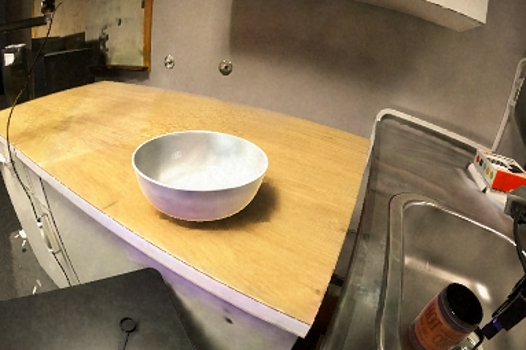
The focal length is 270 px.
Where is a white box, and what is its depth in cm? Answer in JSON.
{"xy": [471, 170], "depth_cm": 64.4}
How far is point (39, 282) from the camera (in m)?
1.132
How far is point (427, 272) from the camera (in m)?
0.476
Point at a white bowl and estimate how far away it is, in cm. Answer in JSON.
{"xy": [221, 180], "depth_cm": 40.7}
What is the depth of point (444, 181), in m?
0.557
